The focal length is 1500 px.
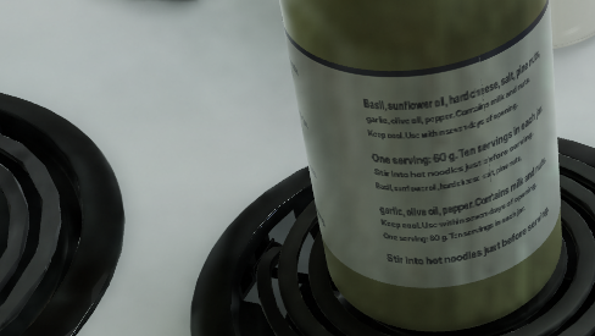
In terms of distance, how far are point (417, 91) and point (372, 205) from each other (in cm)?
5.0

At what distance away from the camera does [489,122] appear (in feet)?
1.507

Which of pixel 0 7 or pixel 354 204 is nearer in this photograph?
pixel 354 204

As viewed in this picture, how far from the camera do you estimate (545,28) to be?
465mm

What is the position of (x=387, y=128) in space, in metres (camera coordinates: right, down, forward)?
(0.027, -0.012, 0.458)

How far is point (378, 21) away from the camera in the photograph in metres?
0.436

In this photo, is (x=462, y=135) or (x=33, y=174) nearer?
(x=462, y=135)

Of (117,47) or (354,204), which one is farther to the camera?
(117,47)

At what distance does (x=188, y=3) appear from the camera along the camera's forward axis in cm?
74.0

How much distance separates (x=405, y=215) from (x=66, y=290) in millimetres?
153

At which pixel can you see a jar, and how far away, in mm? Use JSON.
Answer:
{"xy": [426, 166], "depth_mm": 464}

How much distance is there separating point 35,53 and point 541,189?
0.312m

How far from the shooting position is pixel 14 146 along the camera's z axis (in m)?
0.638

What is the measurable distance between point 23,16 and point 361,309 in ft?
0.997

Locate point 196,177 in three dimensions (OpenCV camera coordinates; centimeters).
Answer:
(-4.2, 0.4, 62.4)

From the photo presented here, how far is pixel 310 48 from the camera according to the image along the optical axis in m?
0.457

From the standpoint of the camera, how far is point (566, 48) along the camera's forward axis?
0.670 metres

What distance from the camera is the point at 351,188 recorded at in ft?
1.581
